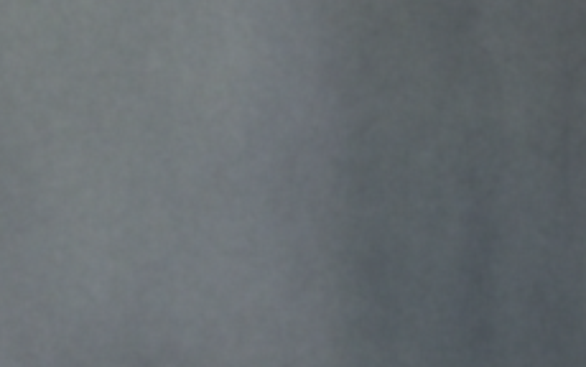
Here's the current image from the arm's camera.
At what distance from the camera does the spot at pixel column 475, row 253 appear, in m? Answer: 0.039 m.
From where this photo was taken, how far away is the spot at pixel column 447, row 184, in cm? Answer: I'd estimate 3.9 cm.
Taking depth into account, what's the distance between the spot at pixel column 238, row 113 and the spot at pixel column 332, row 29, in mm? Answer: About 6 mm apart.
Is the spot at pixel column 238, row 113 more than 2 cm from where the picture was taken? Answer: Yes
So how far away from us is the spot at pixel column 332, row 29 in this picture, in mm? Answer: It's about 39 mm away.
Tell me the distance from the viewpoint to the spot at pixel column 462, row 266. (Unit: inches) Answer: It's roughly 1.5 in from the lens.
